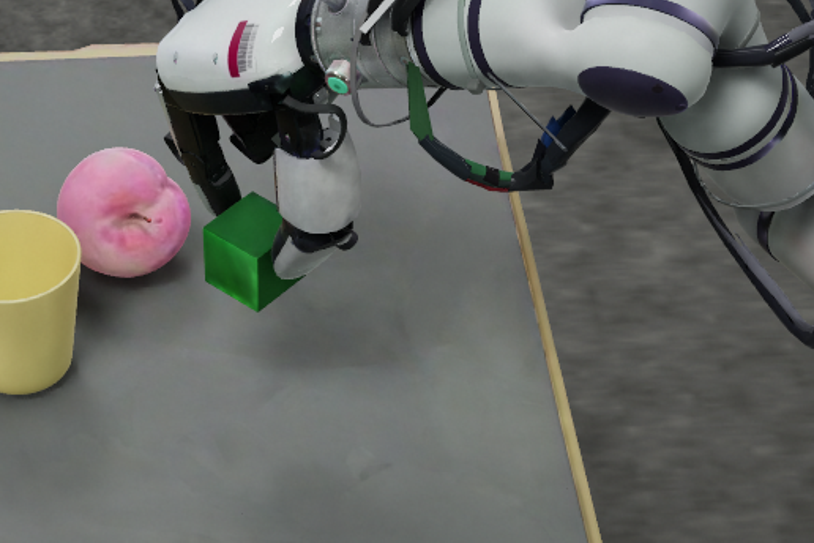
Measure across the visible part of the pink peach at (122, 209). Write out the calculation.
Actual span ≈ 7.7 cm
Edges: (92, 154), (156, 269)
Span in the image = √((156 − 92)² + (269 − 154)²) = 132 px
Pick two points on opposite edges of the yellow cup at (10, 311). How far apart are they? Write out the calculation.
Actual span ≈ 10.3 cm
Edges: (10, 210), (10, 394)
Span in the image = 394 − 210 = 184 px
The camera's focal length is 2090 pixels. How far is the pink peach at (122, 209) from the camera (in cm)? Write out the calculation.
Depth = focal length × actual span / span in the image = 2090 × 7.7 / 132 = 121.9 cm
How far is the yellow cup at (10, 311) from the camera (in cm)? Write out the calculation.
Depth = focal length × actual span / span in the image = 2090 × 10.3 / 184 = 117.0 cm
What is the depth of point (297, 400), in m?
1.184
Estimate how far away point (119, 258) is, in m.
1.217
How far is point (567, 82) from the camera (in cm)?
88.3
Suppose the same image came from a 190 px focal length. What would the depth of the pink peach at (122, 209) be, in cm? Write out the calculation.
Depth = focal length × actual span / span in the image = 190 × 7.7 / 132 = 11.1 cm
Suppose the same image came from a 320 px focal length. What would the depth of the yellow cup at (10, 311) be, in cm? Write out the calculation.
Depth = focal length × actual span / span in the image = 320 × 10.3 / 184 = 17.9 cm
